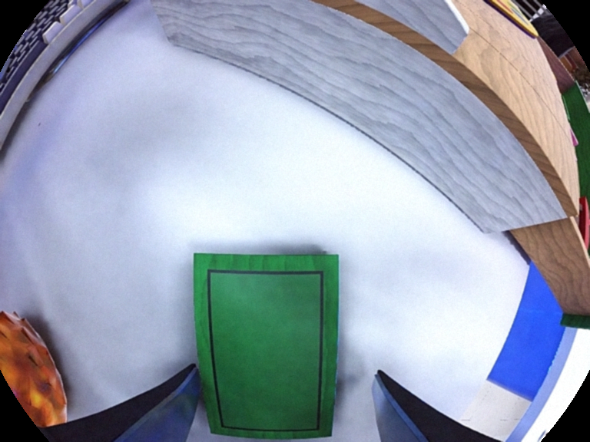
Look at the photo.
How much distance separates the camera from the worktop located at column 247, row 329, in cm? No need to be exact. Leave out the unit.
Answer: 6
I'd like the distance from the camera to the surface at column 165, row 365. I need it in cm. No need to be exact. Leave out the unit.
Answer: 7
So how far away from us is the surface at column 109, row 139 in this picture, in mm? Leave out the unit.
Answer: 85
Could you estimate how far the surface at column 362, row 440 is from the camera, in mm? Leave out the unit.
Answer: 67
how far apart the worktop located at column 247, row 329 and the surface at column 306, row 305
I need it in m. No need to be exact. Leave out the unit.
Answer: 0.02
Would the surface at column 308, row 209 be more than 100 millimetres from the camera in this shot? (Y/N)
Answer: N.
